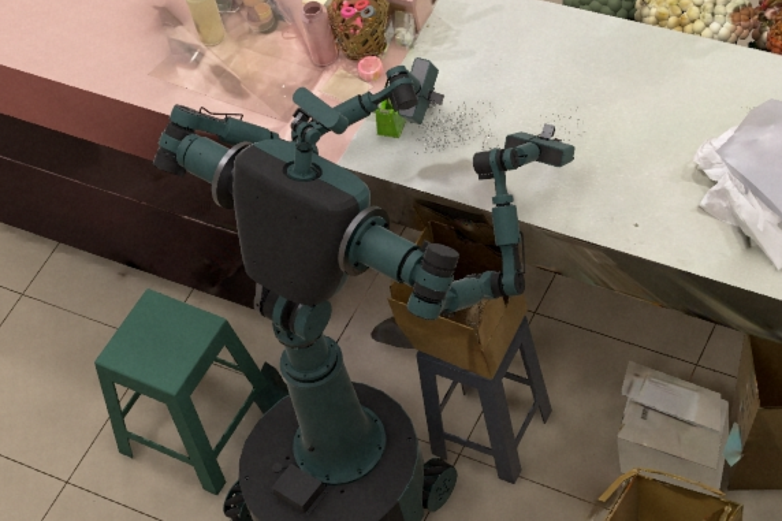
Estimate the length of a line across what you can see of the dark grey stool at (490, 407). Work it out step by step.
True size ≈ 34.3 cm
Edge pixels: (427, 425), (546, 392)
Size in pixels = sqrt((546 - 427)^2 + (425 - 392)^2) = 123 px
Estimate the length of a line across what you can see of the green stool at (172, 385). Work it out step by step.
True size ≈ 44.7 cm
Edge pixels: (109, 340), (235, 430)
Size in pixels = sqrt((235 - 109)^2 + (430 - 340)^2) = 155 px
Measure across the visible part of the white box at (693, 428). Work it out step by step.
True size ≈ 31.2 cm
Edge pixels: (623, 416), (740, 436)
Size in pixels = sqrt((740 - 623)^2 + (436 - 416)^2) = 119 px
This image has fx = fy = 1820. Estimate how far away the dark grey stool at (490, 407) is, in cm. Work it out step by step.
Distance = focal length * true size / size in pixels = 1820 * 34.3 / 123 = 507.5 cm
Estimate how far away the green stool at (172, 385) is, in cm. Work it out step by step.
Distance = focal length * true size / size in pixels = 1820 * 44.7 / 155 = 524.9 cm
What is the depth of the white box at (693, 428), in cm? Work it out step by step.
Distance = focal length * true size / size in pixels = 1820 * 31.2 / 119 = 477.2 cm
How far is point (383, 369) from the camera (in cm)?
530.1
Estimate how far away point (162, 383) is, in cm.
484.5
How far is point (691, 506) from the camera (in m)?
4.444
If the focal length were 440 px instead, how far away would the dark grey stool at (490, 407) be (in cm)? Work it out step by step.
Distance = focal length * true size / size in pixels = 440 * 34.3 / 123 = 122.7 cm
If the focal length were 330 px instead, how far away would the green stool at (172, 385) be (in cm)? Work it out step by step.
Distance = focal length * true size / size in pixels = 330 * 44.7 / 155 = 95.2 cm
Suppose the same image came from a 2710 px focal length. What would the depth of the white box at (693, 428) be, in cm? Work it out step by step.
Distance = focal length * true size / size in pixels = 2710 * 31.2 / 119 = 710.5 cm
